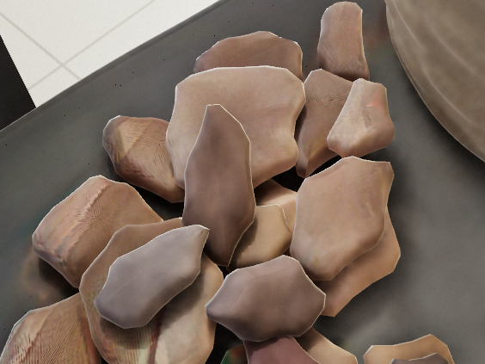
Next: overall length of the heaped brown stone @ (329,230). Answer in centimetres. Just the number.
3.6
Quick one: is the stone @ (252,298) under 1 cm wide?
No.
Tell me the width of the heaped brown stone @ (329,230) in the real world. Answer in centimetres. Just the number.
2.4
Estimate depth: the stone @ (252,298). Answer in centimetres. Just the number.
14.7
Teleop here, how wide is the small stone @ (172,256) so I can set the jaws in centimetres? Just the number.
1.5
